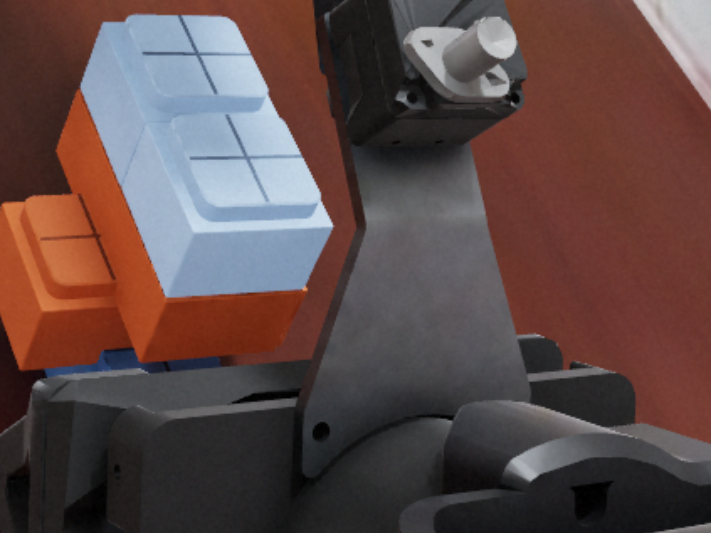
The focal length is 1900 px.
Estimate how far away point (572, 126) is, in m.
0.585
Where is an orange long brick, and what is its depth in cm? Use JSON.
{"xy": [78, 311], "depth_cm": 40.0}
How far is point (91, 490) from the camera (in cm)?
31.5
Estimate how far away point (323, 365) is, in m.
0.315
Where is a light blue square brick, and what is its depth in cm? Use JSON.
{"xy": [184, 205], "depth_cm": 37.8}
